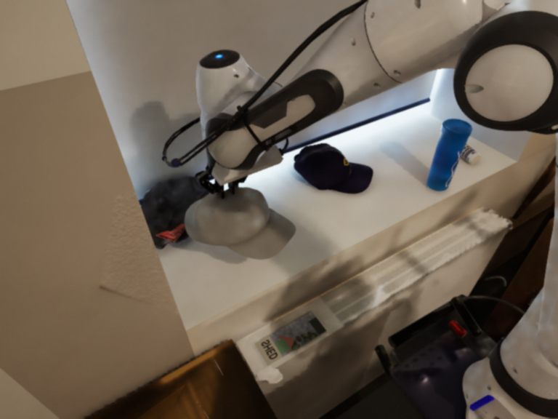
[request] Between the black cap located at (322, 163) and the grey cap located at (242, 209), which is at greater depth?
[reply] black cap
[request] Can you tell if the surface at (320, 188) is closer to the camera than the surface at (72, 357)?
[reply] no
[request] From the camera, how far is the surface at (388, 241)? (Unit: inches) Digits only.
[reply] 44.6
[request] What's the range from the camera to the surface at (503, 260)? (Unit: inches) Digits only.
[reply] 78.6
